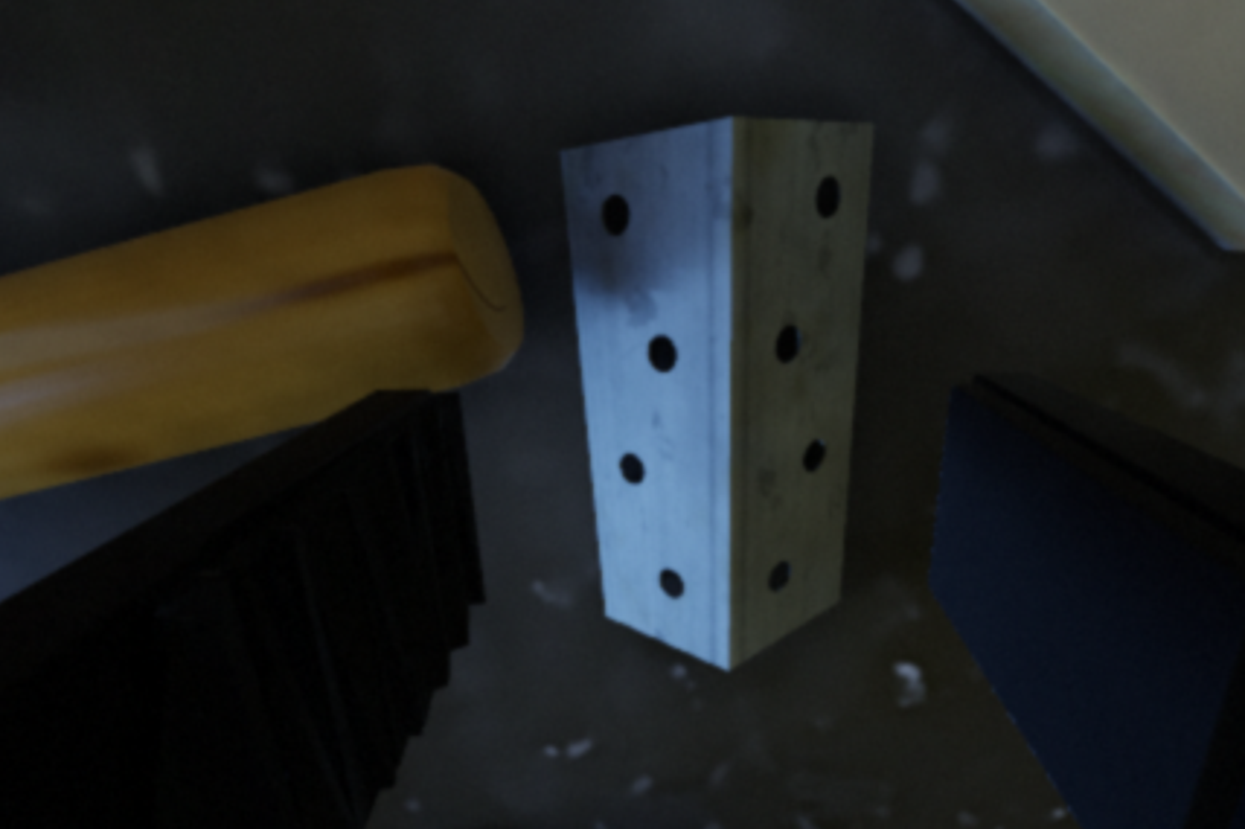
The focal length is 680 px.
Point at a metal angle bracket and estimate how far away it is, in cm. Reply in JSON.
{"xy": [743, 222], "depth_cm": 9.0}
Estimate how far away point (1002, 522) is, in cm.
6.7
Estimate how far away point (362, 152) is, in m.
0.10
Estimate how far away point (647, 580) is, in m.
0.12
